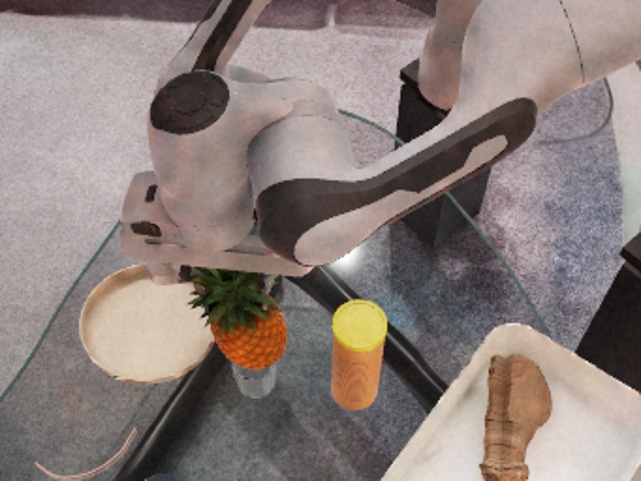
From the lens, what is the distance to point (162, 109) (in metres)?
0.752

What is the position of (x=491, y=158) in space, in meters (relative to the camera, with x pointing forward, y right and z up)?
(0.765, 0.149, 0.071)

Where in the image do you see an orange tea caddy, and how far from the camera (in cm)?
(367, 329), 108.5 cm

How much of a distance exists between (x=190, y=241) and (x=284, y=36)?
4.622ft

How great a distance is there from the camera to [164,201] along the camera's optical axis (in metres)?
0.843

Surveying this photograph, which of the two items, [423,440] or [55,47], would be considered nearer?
[423,440]

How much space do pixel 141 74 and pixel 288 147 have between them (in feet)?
4.715

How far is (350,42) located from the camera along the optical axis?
216.8 centimetres

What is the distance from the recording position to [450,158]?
29.12 inches

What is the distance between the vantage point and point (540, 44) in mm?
738

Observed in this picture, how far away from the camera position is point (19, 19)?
2.206 meters

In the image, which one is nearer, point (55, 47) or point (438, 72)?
point (438, 72)

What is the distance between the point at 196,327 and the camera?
1.302m

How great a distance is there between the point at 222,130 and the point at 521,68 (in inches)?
10.09

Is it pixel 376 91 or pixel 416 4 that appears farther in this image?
pixel 416 4

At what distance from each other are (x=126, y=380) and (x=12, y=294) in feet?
2.116

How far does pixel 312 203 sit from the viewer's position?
0.730 meters

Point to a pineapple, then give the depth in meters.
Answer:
(252, 341), 1.054 meters

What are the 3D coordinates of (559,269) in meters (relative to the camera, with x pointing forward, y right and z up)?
(1.811, 0.493, -0.060)
